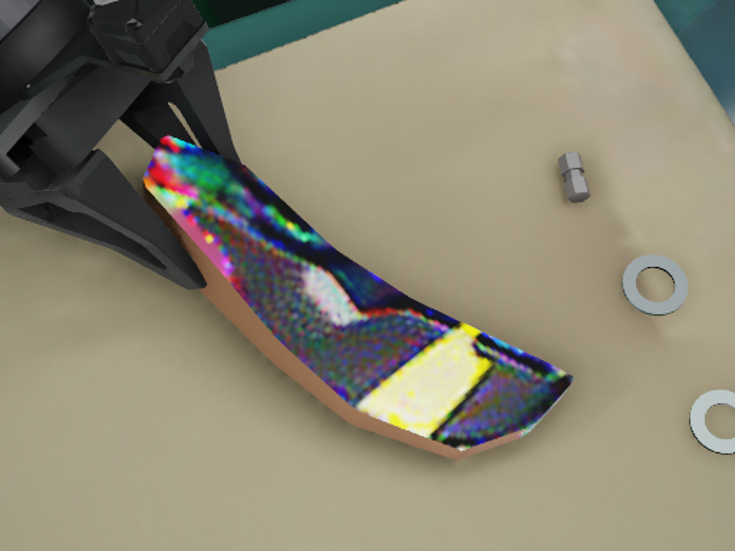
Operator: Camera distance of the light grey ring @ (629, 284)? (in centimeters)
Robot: 73.8 cm
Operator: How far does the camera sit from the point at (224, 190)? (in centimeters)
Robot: 67.9 cm
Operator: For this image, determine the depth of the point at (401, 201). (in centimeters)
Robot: 74.9 cm
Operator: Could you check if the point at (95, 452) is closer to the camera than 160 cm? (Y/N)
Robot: Y
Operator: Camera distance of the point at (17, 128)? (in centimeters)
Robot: 63.3 cm
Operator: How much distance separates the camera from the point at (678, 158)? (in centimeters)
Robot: 76.7 cm
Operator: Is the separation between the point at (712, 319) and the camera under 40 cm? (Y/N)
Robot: N
